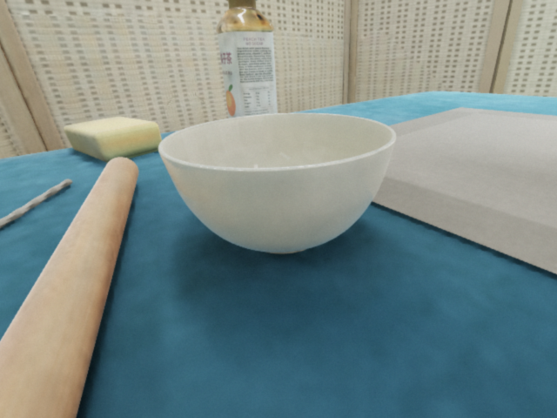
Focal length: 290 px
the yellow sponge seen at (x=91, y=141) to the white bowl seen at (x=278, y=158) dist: 235 millimetres
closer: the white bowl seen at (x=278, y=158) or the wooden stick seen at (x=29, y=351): the wooden stick
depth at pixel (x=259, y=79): 366 millimetres
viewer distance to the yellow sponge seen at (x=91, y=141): 327 millimetres
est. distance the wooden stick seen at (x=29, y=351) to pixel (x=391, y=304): 123 millimetres
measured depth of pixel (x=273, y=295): 131 millimetres
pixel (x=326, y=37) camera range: 998 millimetres
